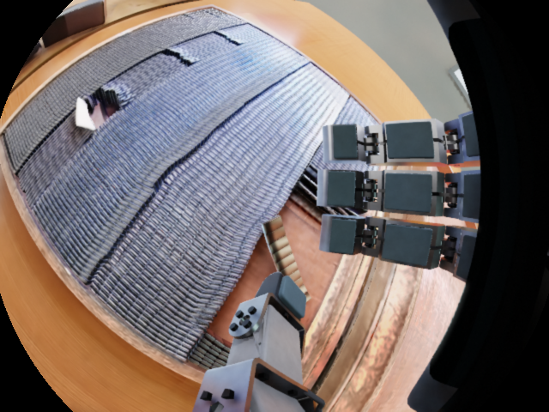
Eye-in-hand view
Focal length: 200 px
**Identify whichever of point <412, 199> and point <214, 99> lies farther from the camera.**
Point <214, 99>

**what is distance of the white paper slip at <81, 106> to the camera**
3.7 inches

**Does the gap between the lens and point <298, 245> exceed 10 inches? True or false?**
False

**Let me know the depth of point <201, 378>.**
3.6 inches

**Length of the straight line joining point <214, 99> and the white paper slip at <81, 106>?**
4.9 inches

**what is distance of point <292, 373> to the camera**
2.3 inches

